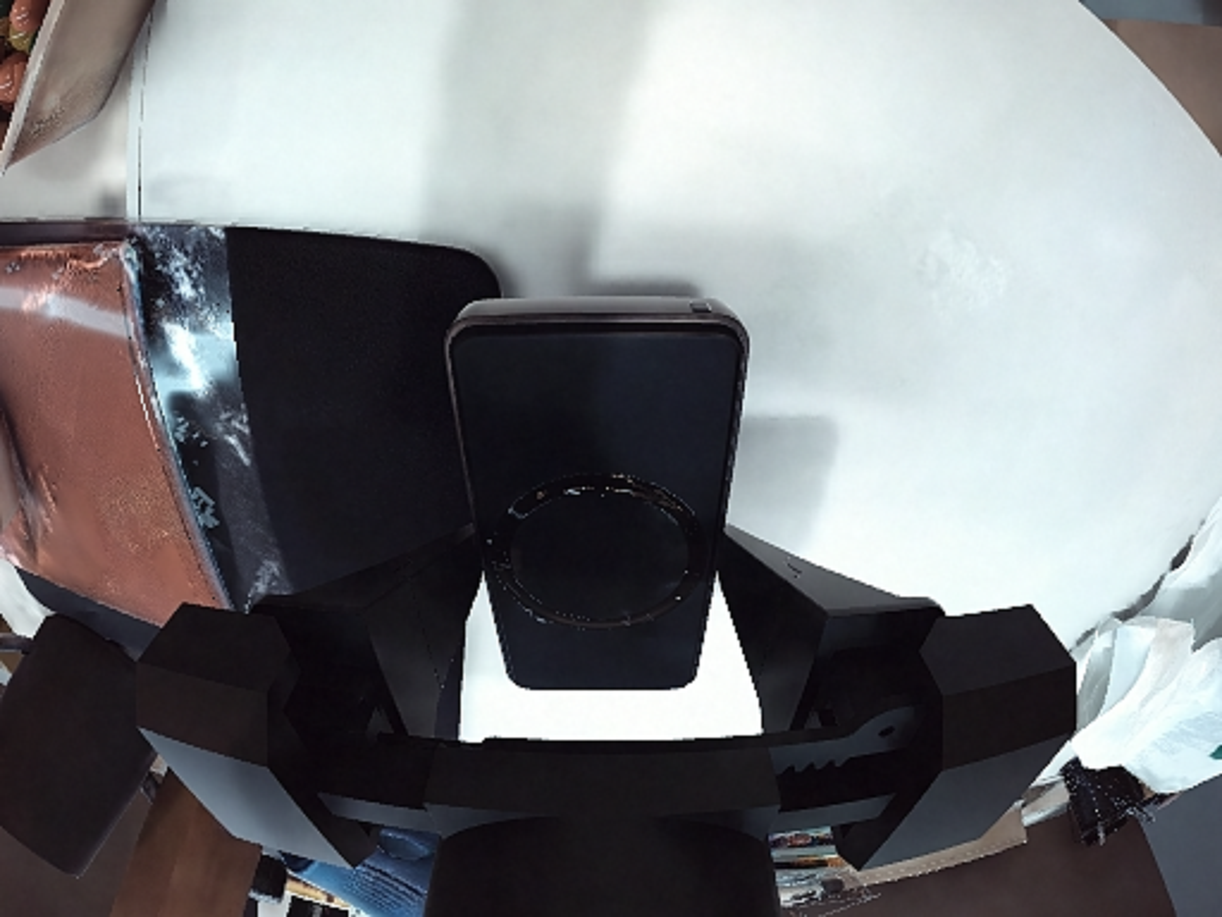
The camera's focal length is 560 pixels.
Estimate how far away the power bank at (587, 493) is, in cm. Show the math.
Real span ~ 6.8 cm
Opposite edges: (467, 493), (729, 493)
Span in pixels = 729 - 467 = 262 px
Distance from the camera = focal length * real span / span in pixels = 560 * 6.8 / 262 = 14.5 cm
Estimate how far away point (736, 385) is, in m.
0.125
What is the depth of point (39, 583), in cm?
23.9
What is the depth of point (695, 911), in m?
0.051
